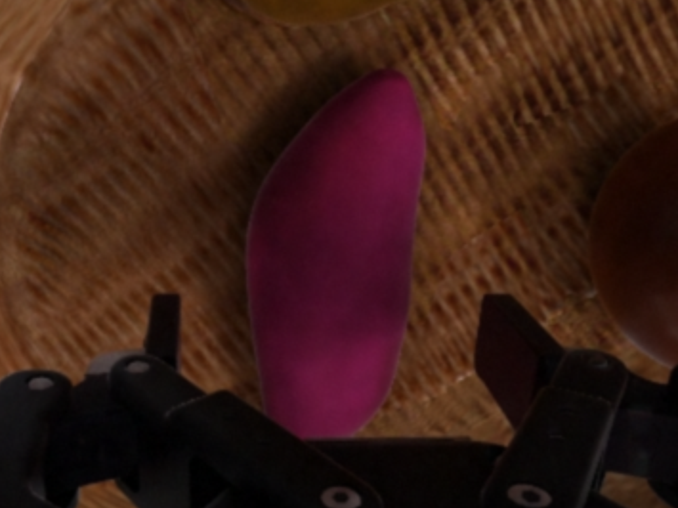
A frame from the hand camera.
Prompt: From the wrist cam's point of view, where is the spot at (184, 340) relative to the gripper's aim, horizontally and vertically?
A: right by 4 centimeters / up by 2 centimeters B: left by 4 centimeters / down by 2 centimeters C: left by 4 centimeters / up by 2 centimeters D: right by 4 centimeters / down by 2 centimeters
Response: B

Prompt: Is the spot at (25, 287) rightward of where the gripper currently is?
A: No B: Yes
Response: A

Prompt: How much approach distance remains between the fingertips and the spot at (184, 340)?
A: 2 centimeters B: 7 centimeters C: 1 centimeter D: 3 centimeters
Response: D

